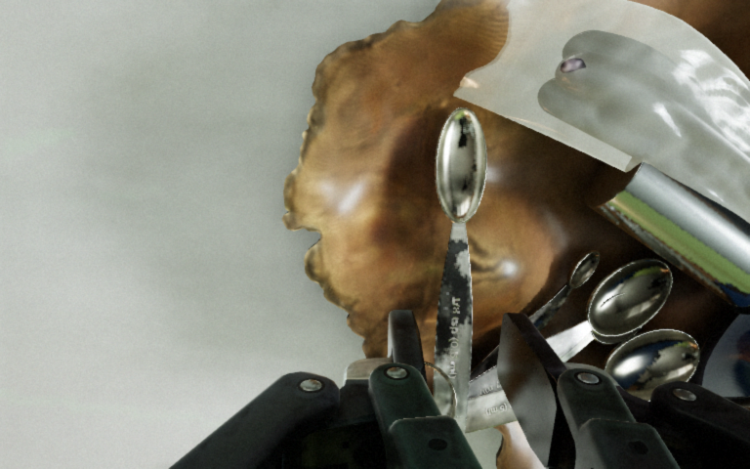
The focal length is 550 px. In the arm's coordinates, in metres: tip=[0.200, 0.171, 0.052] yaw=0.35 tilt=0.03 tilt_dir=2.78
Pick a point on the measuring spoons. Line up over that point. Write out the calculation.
Measuring spoons: at (481, 397)
Spot straight below the gripper: (437, 289)
Offset right in the image ~ 0.021 m
Offset up in the image ~ -0.043 m
Image right, in the arm's axes = (cos(yaw), sin(yaw)) = (cos(0.35), sin(0.35)) = (0.939, 0.343)
Image up, in the arm's axes = (-sin(yaw), cos(yaw)) = (-0.343, 0.939)
Move = offset right * image right + offset up * image up = 0.021 * (0.939, 0.343) + (-0.043) * (-0.343, 0.939) = (0.034, -0.033) m
Goal = tip + move = (0.200, 0.171) + (0.034, -0.033) = (0.234, 0.138) m
Distance to move = sqrt(0.034**2 + (-0.033)**2) = 0.047 m
Already lined up (within 0.02 m)? 0.047 >= 0.02, so no
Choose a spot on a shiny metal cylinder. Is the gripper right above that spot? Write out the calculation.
Shiny metal cylinder: at (688, 235)
Spot straight below the gripper: (437, 289)
Offset right in the image ~ 0.094 m
Offset up in the image ~ 0.025 m
Image right, in the arm's axes = (cos(yaw), sin(yaw)) = (cos(0.35), sin(0.35)) = (0.939, 0.343)
Image up, in the arm's axes = (-sin(yaw), cos(yaw)) = (-0.343, 0.939)
Move = offset right * image right + offset up * image up = 0.094 * (0.939, 0.343) + 0.025 * (-0.343, 0.939) = (0.080, 0.056) m
Goal = tip + move = (0.200, 0.171) + (0.080, 0.056) = (0.280, 0.227) m
Distance to move = sqrt(0.080**2 + 0.056**2) = 0.098 m
Lined up (within 0.02 m)? 0.098 >= 0.02, so no
